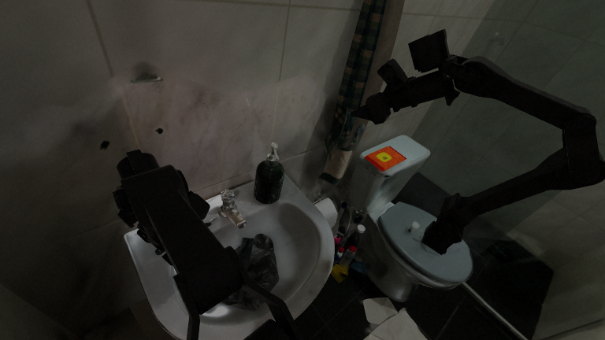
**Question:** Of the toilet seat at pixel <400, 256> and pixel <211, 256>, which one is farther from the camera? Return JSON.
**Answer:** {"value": "toilet seat at pixel <400, 256>"}

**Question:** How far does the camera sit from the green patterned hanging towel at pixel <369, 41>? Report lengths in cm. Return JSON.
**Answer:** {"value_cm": 59.0}

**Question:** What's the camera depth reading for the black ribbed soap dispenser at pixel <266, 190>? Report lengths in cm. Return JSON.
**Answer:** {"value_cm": 65.0}

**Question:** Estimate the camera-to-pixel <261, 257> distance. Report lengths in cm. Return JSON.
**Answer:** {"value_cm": 66.2}

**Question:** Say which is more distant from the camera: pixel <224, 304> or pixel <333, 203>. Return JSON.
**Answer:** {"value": "pixel <333, 203>"}

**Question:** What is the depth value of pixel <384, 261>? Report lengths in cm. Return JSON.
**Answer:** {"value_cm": 131.9}

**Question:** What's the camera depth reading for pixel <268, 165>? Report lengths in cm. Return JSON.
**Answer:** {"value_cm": 62.3}

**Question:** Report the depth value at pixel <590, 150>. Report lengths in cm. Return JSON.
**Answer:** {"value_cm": 41.2}

